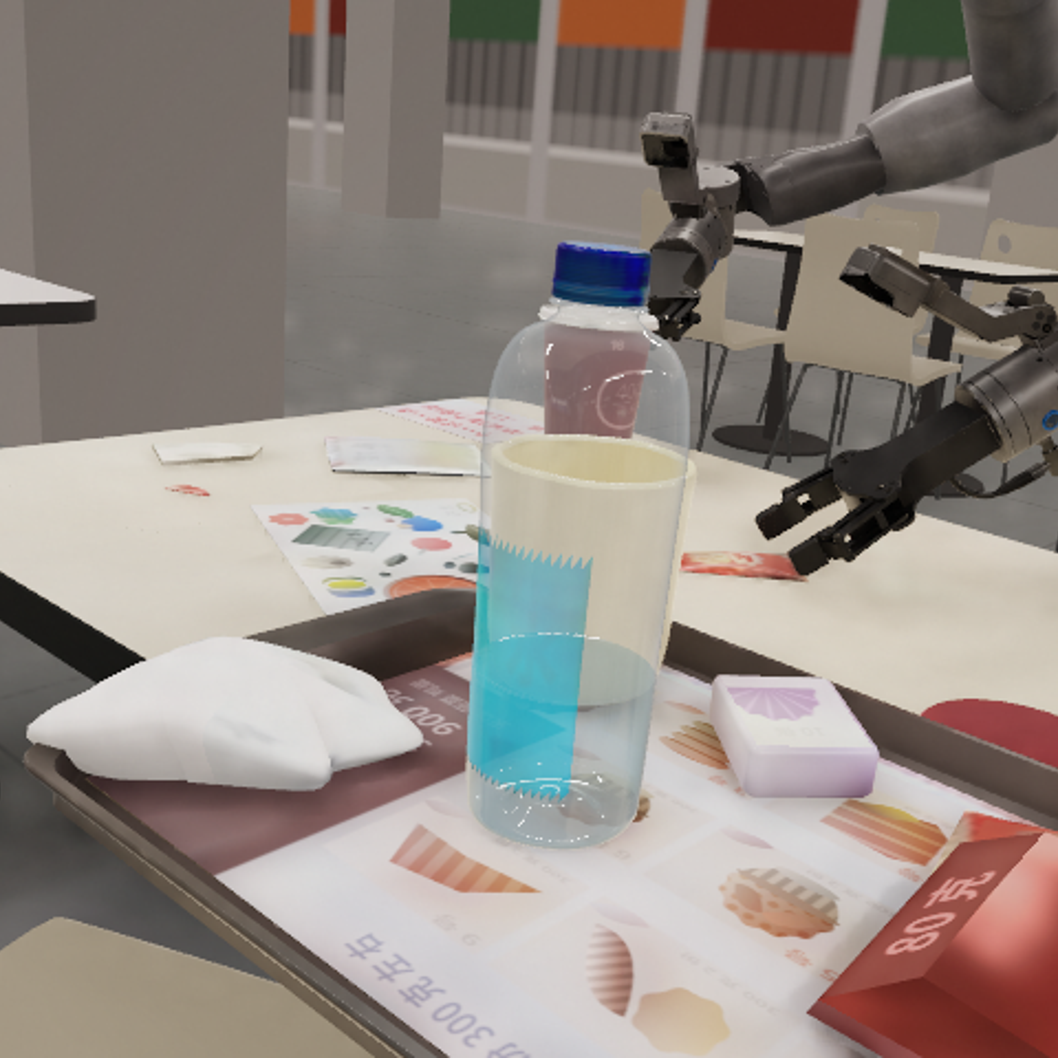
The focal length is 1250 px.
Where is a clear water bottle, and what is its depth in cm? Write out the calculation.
Position in the image: (536, 730)
Endpoints: (546, 848), (599, 306)
Apparent span = √((599 − 546)² + (848 − 306)²) = 545 px
Real span ≈ 18.3 cm
Distance = focal length × real span ÷ apparent span = 1250 × 18.3 ÷ 545 = 42.0 cm
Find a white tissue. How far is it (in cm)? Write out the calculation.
Position in the image: (146, 708)
Endpoints: (64, 701), (414, 723)
Apparent span = √((414 − 64)² + (723 − 701)²) = 351 px
Real span ≈ 12.6 cm
Distance = focal length × real span ÷ apparent span = 1250 × 12.6 ÷ 351 = 44.9 cm
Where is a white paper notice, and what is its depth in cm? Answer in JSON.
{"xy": [472, 422], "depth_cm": 109.7}
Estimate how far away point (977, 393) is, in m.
0.766
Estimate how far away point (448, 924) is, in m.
0.390
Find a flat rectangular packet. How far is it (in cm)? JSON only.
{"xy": [437, 463], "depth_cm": 92.1}
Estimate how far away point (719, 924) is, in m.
0.404
